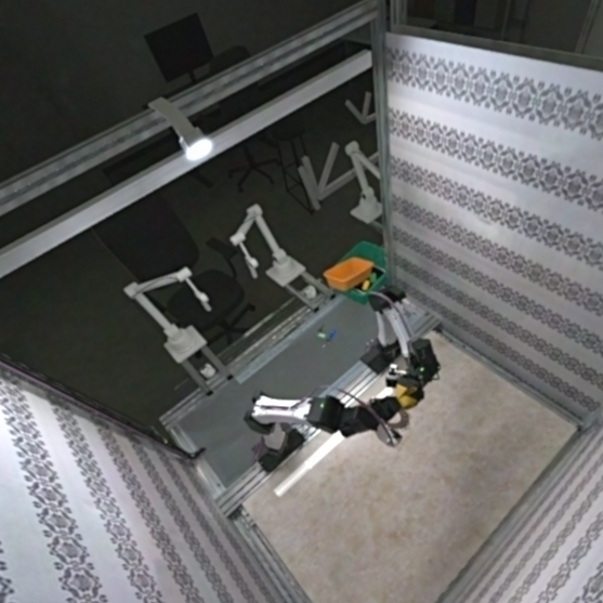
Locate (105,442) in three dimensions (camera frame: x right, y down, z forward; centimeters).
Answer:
(-50.8, 40.8, 92.3)

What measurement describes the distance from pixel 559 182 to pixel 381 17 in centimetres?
61.9

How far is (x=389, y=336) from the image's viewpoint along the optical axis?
1.235m

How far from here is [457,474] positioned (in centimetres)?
98.3

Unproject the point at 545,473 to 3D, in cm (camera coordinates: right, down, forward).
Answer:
(88.3, 61.2, 91.3)

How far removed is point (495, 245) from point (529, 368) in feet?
1.725

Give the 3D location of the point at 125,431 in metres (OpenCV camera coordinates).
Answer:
(-0.537, 0.447, 1.087)

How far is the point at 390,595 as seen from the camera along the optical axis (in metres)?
0.791

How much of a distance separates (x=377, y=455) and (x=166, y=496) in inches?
28.22

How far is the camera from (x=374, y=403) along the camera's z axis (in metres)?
0.818

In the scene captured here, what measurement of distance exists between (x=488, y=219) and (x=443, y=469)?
850 millimetres

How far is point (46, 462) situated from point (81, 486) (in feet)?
0.254

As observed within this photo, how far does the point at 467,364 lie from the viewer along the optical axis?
128.0 cm

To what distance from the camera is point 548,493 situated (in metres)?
0.812

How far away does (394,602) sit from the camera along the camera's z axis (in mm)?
776

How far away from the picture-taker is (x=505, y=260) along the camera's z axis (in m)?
1.026

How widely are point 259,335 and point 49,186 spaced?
1057mm

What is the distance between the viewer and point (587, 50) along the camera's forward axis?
168.0 cm
